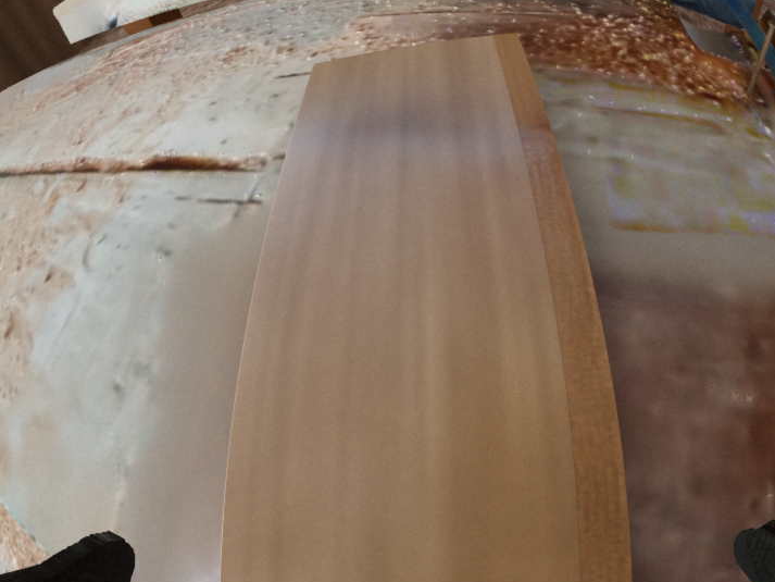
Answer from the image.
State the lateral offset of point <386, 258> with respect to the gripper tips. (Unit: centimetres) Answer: 1.1 centimetres to the left
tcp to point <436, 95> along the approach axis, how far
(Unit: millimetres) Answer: roughly 62 millimetres
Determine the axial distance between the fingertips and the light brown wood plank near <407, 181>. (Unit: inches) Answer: roughly 1.8 inches
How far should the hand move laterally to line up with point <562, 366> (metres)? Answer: 0.024 metres to the right
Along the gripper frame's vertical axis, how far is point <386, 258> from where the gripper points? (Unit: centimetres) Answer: 5.3 centimetres up
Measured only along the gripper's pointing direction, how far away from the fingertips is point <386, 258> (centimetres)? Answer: roughly 3.4 centimetres
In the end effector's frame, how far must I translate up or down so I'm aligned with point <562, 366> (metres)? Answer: 0.031 metres up
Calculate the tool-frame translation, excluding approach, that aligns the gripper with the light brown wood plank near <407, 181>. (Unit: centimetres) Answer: 0.7 centimetres to the left, 7.4 centimetres up
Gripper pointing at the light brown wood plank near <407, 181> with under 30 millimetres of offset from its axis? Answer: no
